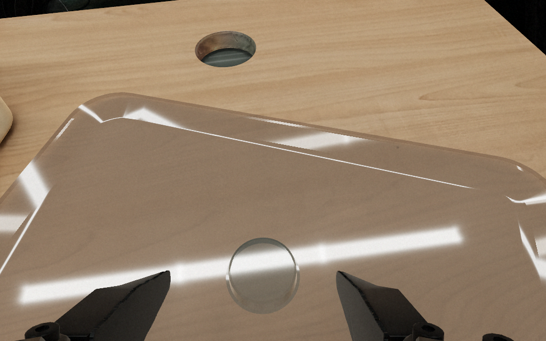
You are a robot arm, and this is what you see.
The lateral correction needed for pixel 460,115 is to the right.
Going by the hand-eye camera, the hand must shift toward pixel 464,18 up.
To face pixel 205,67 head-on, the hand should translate 2 inches to the left and 5 inches up.
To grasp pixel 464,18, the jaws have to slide right.
